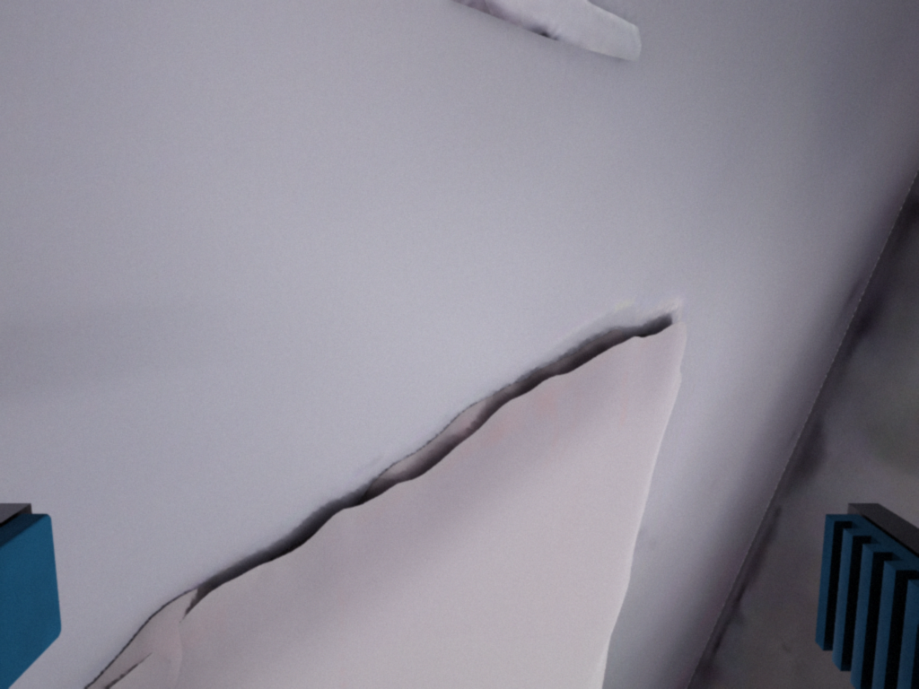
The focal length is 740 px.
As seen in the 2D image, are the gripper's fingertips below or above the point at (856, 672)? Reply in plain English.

In the 2D image, the gripper's fingertips are above the point at (856, 672).

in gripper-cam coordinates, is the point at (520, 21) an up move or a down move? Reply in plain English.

Seen from the hand camera, aiming at the point at (520, 21) calls for a shift up.

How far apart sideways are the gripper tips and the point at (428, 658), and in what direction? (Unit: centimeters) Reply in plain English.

The lateral shift required before the jaws line up with the point at (428, 658) is 1.1 cm to the left.

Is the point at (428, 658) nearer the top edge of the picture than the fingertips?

No.

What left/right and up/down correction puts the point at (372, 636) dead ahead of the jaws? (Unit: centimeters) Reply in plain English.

Relative to where the gripper currently aims, the point at (372, 636) lies 3.1 cm to the left and 11.4 cm down.

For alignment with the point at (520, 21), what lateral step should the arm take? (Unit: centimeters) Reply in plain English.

For the fingers to line up with the point at (520, 21), the hand should shift 2.1 cm to the right.

